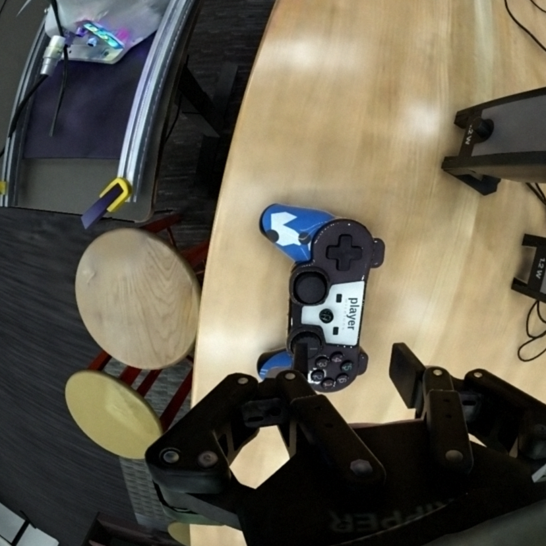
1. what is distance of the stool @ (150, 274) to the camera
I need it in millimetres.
572
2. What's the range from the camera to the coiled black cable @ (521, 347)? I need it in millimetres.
252
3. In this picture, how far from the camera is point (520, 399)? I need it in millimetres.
73
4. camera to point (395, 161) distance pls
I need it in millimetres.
220
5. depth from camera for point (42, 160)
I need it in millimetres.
340
